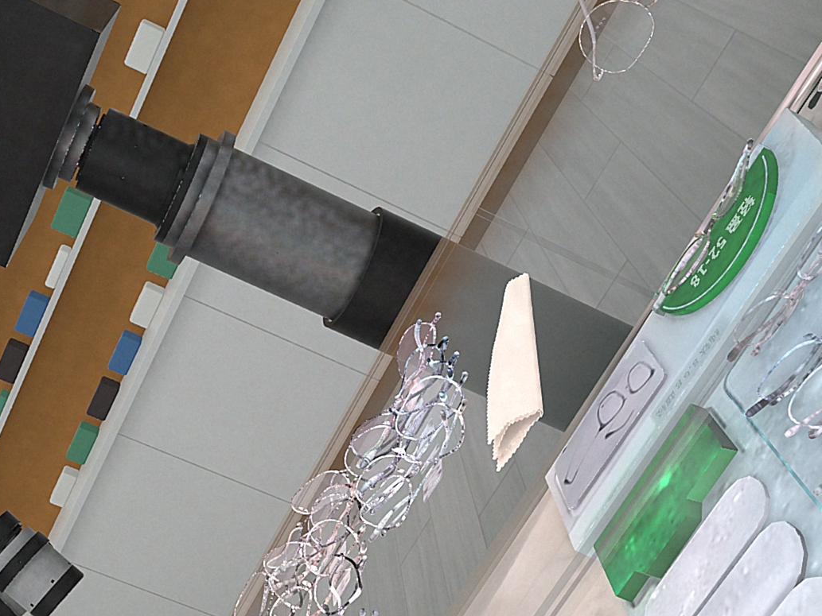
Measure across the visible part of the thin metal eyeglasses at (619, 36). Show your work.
Real span ≈ 5.0 cm
Edges: (619, 0), (619, 72)
Apparent span = 72 − 0 = 72 px
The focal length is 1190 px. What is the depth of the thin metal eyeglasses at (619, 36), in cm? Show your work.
Distance from the camera = focal length × real span / apparent span = 1190 × 5.0 / 72 = 82.6 cm
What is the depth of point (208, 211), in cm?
129.9
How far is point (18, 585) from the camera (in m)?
1.21
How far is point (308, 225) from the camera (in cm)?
133.7
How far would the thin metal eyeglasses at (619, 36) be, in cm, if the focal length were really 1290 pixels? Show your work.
Distance from the camera = focal length × real span / apparent span = 1290 × 5.0 / 72 = 89.6 cm
